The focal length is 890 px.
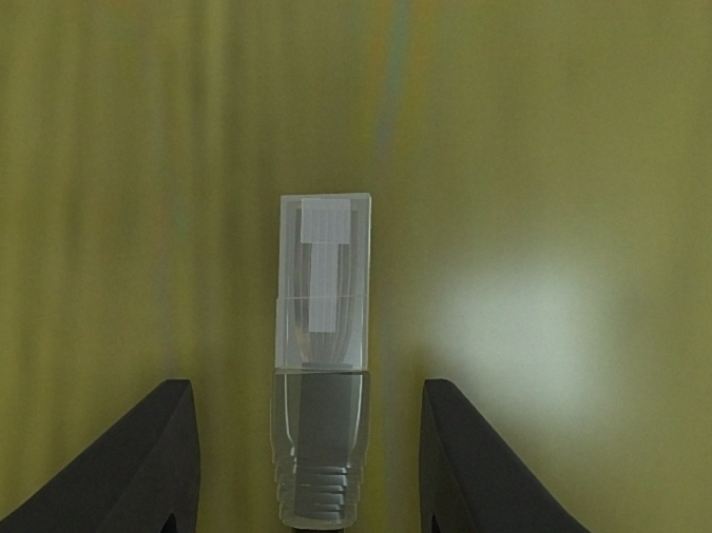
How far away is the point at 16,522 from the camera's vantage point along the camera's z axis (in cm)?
6.4

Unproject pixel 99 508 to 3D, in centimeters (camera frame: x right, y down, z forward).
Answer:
(-1.9, 1.8, 6.7)

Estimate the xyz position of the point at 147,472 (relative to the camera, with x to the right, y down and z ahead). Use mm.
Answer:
(-18, 18, 77)

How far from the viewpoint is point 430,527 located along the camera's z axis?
0.091 meters

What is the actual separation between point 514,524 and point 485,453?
0.013m

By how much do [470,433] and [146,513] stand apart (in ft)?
0.098

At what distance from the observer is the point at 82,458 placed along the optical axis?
76 millimetres

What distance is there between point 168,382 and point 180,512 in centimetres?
1.4

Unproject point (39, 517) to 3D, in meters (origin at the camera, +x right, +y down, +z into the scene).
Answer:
(-0.023, 0.019, 0.065)

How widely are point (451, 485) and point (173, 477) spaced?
29 mm

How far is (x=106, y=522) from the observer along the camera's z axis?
0.217ft

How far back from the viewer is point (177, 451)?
0.295 ft

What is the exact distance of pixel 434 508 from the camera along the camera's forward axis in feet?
0.283

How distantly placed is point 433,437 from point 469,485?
0.054 ft

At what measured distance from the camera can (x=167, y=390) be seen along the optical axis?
0.093 metres

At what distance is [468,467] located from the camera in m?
0.074

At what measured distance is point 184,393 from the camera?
94 mm

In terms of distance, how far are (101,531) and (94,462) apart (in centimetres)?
1.1
